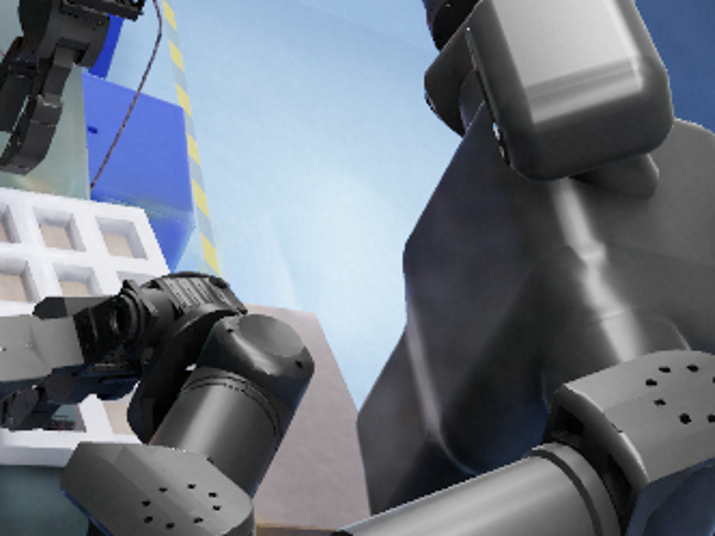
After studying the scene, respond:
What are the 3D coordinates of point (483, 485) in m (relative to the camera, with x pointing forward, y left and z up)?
(0.936, -0.073, -0.126)

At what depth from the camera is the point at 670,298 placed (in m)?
1.065

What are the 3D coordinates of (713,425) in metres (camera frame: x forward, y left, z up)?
(0.941, -0.208, -0.092)

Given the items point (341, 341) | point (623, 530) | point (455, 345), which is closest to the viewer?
point (623, 530)

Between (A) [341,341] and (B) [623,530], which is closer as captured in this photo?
(B) [623,530]

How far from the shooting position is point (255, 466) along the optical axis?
3.409 ft

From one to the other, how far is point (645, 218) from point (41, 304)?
1.516 ft

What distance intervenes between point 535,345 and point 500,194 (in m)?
0.124

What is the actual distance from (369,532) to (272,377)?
0.212 metres

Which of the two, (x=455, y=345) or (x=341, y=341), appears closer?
(x=455, y=345)

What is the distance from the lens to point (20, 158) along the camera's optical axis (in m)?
1.489

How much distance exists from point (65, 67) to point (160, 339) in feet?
1.277

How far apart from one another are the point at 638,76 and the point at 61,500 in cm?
64.5

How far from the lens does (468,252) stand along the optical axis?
1.169 m

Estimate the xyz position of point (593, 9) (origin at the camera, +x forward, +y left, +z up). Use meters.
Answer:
(1.070, -0.155, 0.170)

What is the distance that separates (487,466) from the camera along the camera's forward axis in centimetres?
113.8

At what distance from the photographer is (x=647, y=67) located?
1.024 meters

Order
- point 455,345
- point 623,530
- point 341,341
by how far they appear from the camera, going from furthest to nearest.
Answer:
point 341,341
point 455,345
point 623,530

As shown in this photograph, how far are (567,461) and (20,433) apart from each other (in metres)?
0.599

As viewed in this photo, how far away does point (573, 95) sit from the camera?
1.024 metres

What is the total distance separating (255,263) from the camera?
10.338 ft

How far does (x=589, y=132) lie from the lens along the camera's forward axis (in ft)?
3.394
